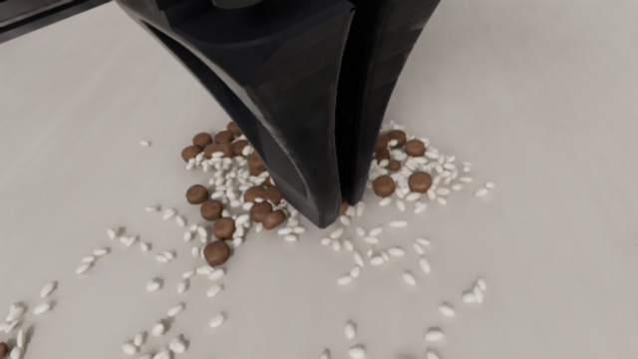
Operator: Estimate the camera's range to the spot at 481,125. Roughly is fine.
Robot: 6 inches.
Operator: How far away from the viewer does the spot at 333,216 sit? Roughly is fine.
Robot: 5 inches.
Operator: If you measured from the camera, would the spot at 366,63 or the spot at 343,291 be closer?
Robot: The spot at 366,63.
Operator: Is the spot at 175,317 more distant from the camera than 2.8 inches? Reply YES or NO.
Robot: YES.
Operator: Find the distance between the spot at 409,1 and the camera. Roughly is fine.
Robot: 3 inches.
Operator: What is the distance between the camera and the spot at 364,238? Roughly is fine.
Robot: 5 inches.
